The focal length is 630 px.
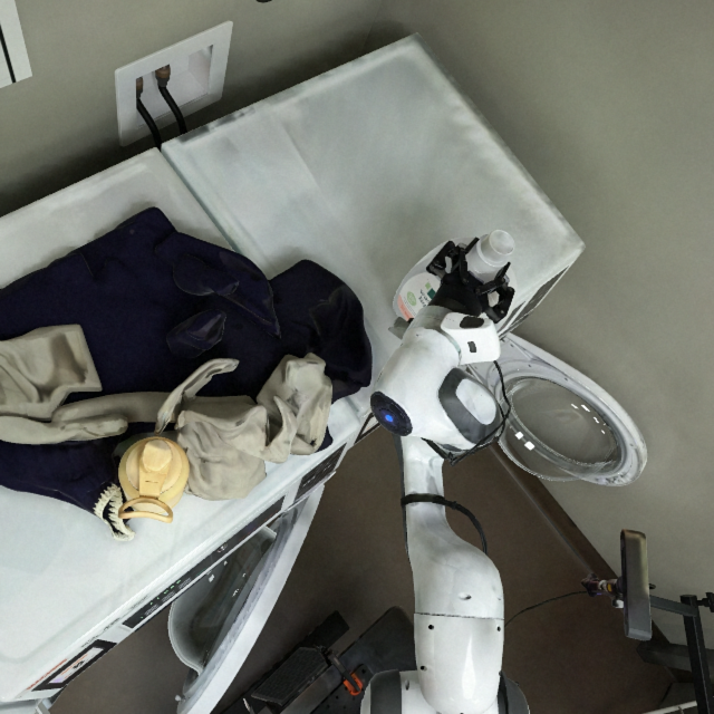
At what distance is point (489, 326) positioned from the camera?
84.8cm

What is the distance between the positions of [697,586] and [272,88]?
6.484 ft

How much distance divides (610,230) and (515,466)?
1.191m

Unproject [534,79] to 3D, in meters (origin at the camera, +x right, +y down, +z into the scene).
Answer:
(0.402, -0.627, 1.435)

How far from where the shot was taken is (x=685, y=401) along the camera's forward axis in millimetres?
1637

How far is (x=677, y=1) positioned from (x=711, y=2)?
0.192 feet

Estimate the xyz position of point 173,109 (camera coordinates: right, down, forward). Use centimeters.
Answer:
(-40.4, -54.4, 139.7)

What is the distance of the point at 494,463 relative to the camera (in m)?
2.488

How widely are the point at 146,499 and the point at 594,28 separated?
1.211m

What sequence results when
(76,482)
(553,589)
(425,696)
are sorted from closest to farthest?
(425,696) → (76,482) → (553,589)

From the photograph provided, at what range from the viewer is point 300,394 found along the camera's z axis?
0.998 meters

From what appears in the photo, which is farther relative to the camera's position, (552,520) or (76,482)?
(552,520)

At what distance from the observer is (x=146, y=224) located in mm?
1079

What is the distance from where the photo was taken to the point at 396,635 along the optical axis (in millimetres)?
1436

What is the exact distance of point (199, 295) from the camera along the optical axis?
41.52 inches

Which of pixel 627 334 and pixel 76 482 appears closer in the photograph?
pixel 76 482

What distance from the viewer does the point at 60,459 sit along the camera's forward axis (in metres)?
0.936
